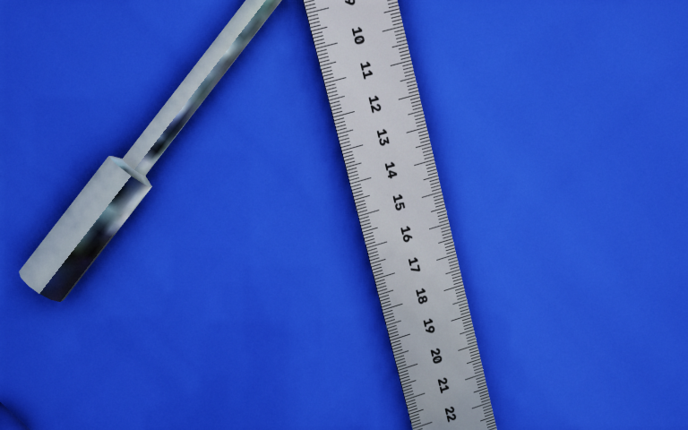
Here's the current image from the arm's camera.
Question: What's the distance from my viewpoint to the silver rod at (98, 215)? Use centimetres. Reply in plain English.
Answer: Around 22.6cm.

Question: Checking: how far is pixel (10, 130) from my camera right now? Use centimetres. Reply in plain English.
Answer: About 23.4cm from the camera.

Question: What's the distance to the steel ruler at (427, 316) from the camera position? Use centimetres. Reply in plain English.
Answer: The camera is 24.8cm from the steel ruler at (427, 316).

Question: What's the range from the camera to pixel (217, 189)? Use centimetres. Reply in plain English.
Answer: That's 24.1cm.

